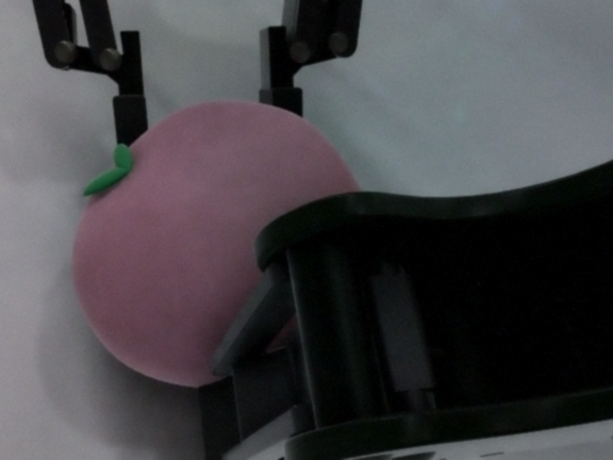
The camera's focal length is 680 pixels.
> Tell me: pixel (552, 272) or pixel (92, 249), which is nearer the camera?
Pixel (552, 272) is in front.
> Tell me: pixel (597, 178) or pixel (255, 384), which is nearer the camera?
Pixel (597, 178) is in front.
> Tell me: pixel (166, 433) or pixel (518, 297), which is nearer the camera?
Pixel (518, 297) is in front.
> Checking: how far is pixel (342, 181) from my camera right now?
Pixel (342, 181) sits about 13 cm away.
